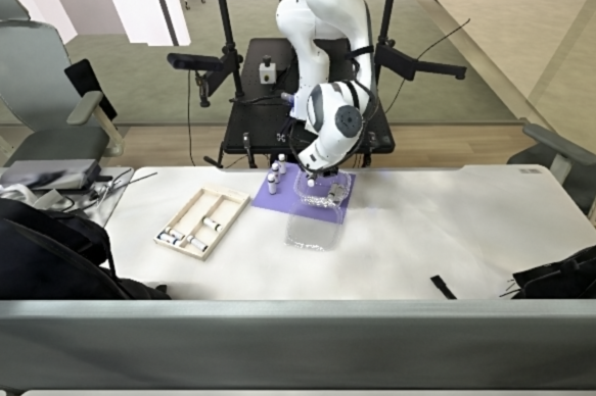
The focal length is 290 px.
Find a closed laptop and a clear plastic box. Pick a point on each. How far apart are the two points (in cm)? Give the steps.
Closed laptop: at (55, 172), depth ≈ 105.1 cm
Clear plastic box: at (303, 226), depth ≈ 93.0 cm
Difference across the image ≈ 91.4 cm
Depth difference = 105.1 - 93.0 = 12.1 cm
Total distance = √(difference across the image² + depth difference²) = √(91.4² + 12.1²) = 92.2 cm
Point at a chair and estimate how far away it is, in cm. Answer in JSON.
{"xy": [588, 185], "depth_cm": 147.2}
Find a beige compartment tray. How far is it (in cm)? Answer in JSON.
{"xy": [191, 216], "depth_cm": 98.6}
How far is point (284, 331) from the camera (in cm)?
38.0
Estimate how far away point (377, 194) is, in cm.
104.7
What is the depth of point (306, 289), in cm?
81.6
